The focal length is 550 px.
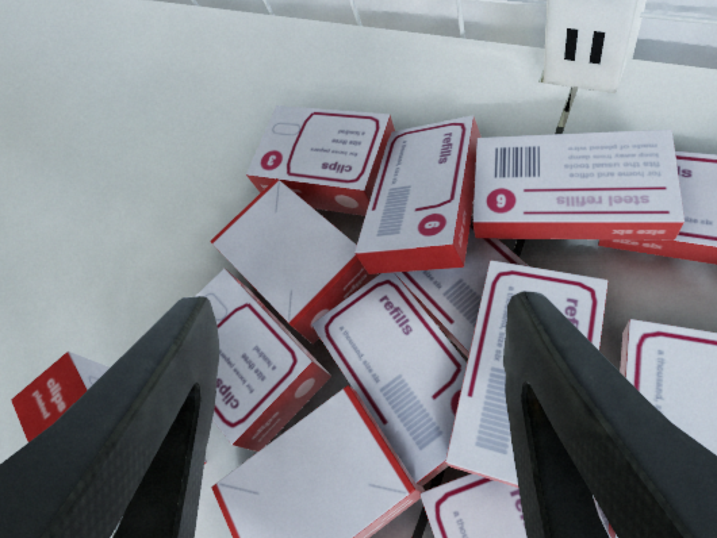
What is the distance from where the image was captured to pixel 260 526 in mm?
171

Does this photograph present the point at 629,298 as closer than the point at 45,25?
Yes

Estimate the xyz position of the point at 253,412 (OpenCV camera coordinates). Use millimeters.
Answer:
(-35, 48, 186)

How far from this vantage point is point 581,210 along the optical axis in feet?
0.597

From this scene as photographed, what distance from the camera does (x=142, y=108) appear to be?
29.8 centimetres

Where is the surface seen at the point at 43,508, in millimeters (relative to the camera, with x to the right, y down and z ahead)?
(-30, 23, 53)

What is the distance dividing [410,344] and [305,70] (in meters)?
0.162

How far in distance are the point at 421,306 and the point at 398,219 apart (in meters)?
0.032

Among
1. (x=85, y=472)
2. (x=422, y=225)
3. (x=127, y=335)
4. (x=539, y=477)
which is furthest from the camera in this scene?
(x=127, y=335)

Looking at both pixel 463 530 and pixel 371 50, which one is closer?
pixel 463 530

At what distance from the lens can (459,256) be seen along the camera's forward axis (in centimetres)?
18.2

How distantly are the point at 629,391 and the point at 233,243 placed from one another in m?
0.170

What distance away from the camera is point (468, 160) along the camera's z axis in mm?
201

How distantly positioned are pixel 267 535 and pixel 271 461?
2.1 centimetres

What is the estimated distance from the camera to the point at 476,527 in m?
0.165

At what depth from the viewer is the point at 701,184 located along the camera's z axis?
0.188 metres

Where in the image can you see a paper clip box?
(325, 454)

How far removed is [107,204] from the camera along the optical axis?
0.900ft
